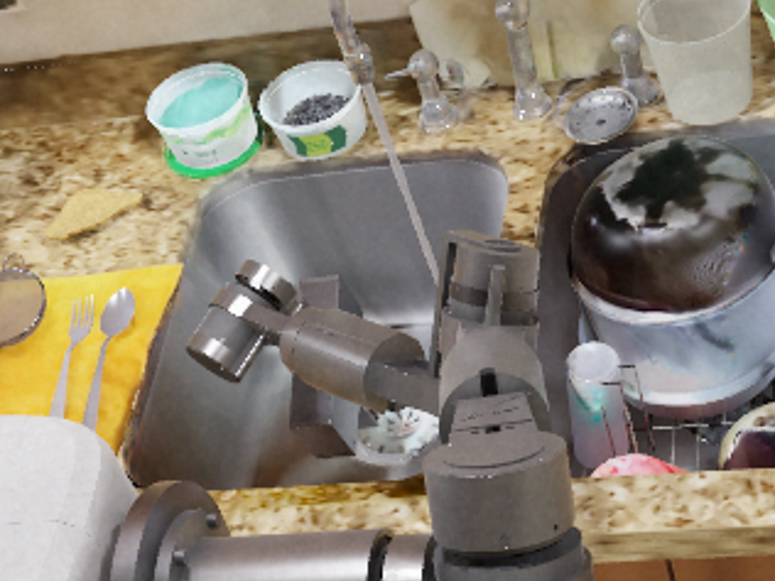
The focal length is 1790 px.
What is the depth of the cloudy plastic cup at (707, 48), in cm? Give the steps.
True span ≈ 9.7 cm
Opposite edges: (650, 50), (750, 47)
Span in the image = √((750 − 650)² + (50 − 47)²) = 100 px
Distance from the camera = focal length × true span / span in the image = 1790 × 9.7 / 100 = 173.6 cm
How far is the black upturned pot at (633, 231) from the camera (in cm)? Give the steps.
True span ≈ 19.5 cm
Opposite edges: (661, 323), (724, 140)
Span in the image = √((724 − 661)² + (323 − 140)²) = 194 px
Distance from the camera = focal length × true span / span in the image = 1790 × 19.5 / 194 = 179.9 cm
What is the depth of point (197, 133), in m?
1.91
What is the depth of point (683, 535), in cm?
148.1
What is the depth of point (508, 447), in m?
1.03
